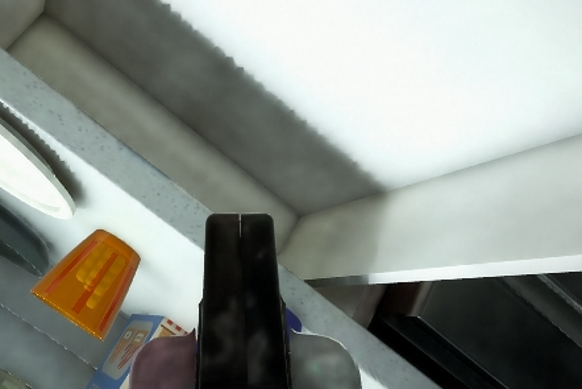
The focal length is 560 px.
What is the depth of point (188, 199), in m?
0.400
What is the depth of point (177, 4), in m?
0.456
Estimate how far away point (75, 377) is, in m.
0.946
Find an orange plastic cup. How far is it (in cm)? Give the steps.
Location: (77, 294)
Edge pixels: (63, 258), (124, 299)
Apparent size = √((124 − 63)² + (299 − 258)²) = 73 px
True size ≈ 6.5 cm
Depth = focal length × true size ÷ apparent size = 560 × 6.5 ÷ 73 = 49.9 cm
